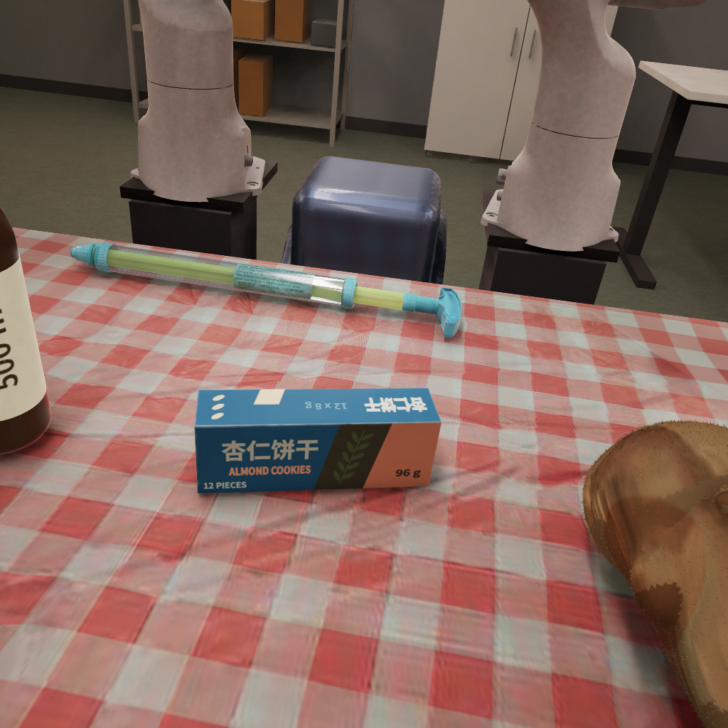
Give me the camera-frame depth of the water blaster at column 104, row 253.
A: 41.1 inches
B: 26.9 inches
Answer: B
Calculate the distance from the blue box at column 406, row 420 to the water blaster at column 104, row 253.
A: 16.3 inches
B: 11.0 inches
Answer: A
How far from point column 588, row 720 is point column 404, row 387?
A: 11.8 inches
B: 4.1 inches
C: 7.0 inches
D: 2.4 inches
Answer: A
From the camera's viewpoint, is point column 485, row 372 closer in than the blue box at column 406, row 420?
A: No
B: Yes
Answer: A
